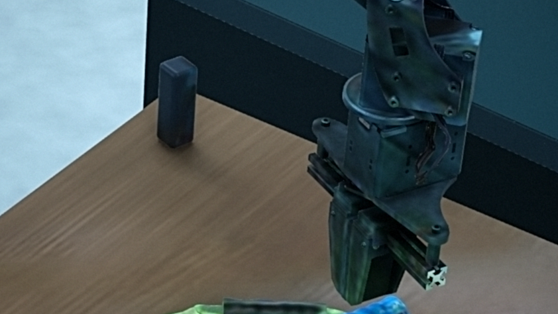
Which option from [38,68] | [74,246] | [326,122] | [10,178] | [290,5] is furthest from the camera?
[38,68]

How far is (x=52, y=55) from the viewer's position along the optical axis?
2.65m

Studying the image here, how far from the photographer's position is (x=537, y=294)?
111.6 centimetres

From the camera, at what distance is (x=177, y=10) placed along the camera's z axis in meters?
1.42

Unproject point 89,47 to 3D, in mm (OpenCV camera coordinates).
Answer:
(-219, -127, 2675)

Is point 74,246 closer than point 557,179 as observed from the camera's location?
Yes

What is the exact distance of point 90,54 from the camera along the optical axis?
266.2 centimetres

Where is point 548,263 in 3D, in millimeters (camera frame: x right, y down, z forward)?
(132, 52, 1137)

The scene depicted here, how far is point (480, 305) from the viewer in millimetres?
1106

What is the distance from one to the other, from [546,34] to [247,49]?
0.657 feet

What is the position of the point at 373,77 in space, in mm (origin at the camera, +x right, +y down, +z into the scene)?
(40, -33, 973)

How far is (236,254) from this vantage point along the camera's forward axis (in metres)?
1.13

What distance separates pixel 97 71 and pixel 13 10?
0.16 m

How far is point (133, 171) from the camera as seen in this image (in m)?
1.18

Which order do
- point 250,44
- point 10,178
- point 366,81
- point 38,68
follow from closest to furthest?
point 366,81 < point 250,44 < point 10,178 < point 38,68

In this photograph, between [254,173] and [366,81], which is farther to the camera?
[254,173]

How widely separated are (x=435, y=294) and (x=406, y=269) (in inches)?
4.20

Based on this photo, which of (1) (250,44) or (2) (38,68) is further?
(2) (38,68)

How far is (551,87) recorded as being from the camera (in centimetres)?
125.0

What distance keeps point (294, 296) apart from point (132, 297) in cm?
7.7

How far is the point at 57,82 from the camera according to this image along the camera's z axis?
2609 mm

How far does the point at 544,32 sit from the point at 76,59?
140.7 centimetres

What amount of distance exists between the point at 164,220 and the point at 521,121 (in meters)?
0.20
